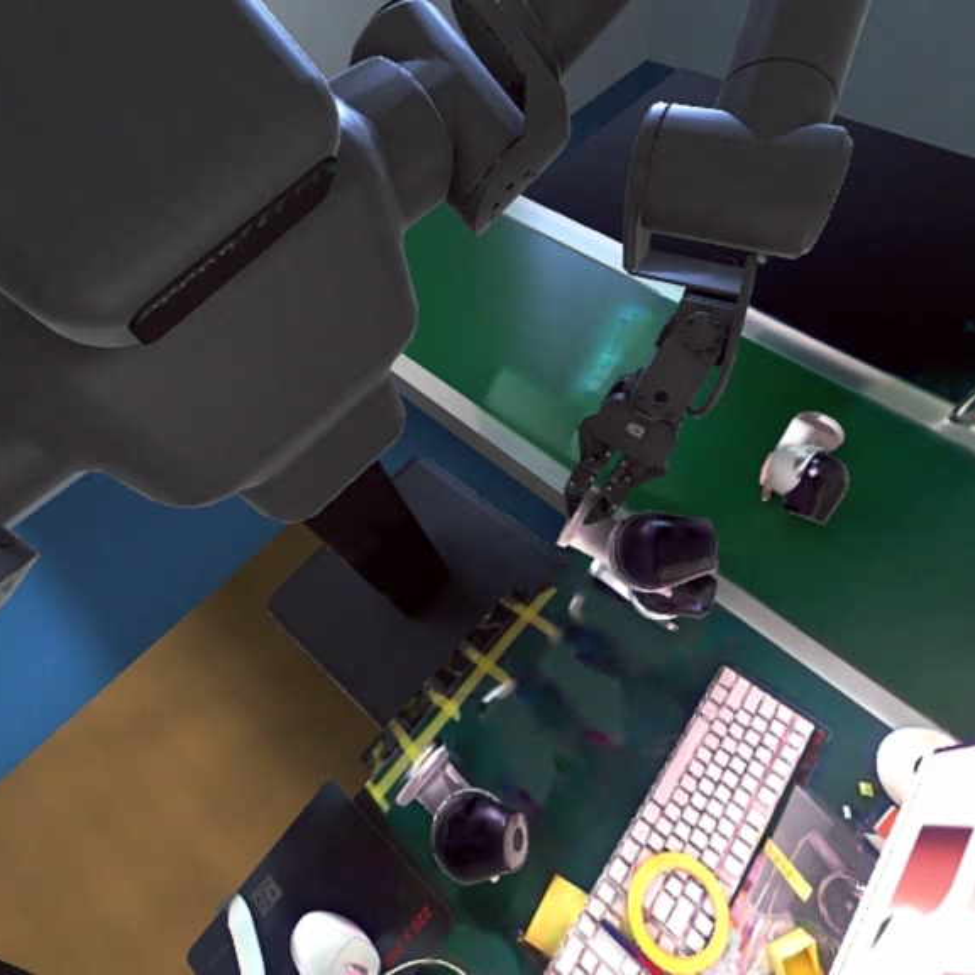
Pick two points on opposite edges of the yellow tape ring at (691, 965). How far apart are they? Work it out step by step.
Physical size ≈ 10.7 cm
Edge pixels: (627, 913), (729, 913)
Size in the image = 729 - 627 = 102 px
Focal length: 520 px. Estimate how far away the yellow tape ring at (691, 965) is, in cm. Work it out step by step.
Depth = focal length × physical size / size in the image = 520 × 10.7 / 102 = 54.5 cm
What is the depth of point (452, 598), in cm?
126.2
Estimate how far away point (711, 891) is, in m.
0.565
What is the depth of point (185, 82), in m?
0.184
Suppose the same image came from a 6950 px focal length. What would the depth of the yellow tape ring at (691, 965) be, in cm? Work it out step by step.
Depth = focal length × physical size / size in the image = 6950 × 10.7 / 102 = 729.1 cm
